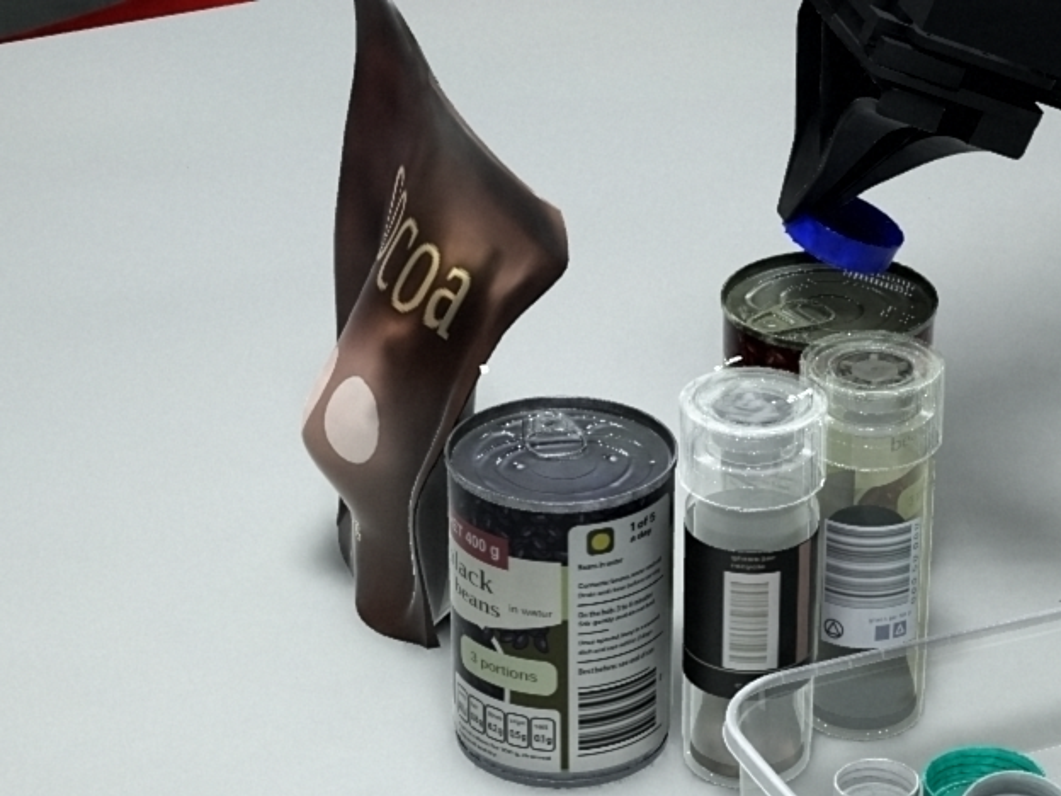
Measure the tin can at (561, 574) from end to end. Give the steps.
Real span ≈ 12.9 cm
Edges: (561, 396), (561, 788)
Span in the image = 788 − 396 = 392 px
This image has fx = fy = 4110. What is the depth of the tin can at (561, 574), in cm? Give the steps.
Distance from the camera = focal length × real span / span in the image = 4110 × 12.9 / 392 = 135.3 cm
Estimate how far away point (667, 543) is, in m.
1.325
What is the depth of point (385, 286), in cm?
138.5
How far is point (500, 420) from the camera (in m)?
1.347
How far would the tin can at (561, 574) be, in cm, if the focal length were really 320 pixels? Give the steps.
Distance from the camera = focal length × real span / span in the image = 320 × 12.9 / 392 = 10.5 cm
